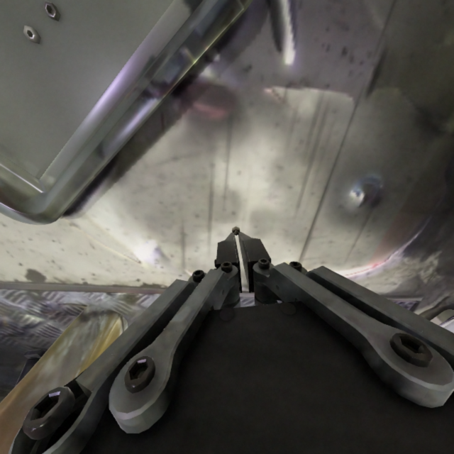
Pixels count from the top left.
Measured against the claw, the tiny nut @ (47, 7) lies left.
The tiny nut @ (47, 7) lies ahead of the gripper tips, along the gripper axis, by 3cm.
